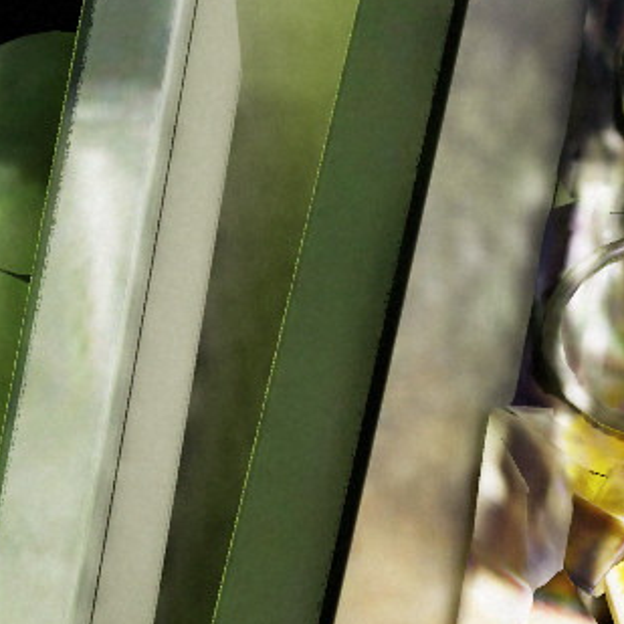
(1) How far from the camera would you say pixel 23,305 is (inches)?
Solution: 25.8 inches
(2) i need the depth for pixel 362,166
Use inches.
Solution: 23.0 inches
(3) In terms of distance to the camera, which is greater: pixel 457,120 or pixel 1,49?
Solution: Pixel 1,49
